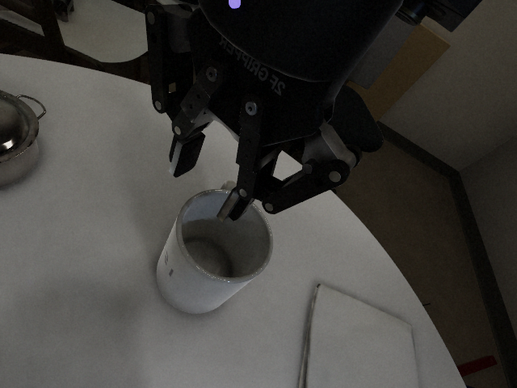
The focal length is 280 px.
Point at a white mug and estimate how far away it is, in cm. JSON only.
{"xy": [202, 276], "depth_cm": 19.7}
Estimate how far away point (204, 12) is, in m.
0.100
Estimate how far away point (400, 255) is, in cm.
160.5
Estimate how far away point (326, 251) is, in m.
0.384
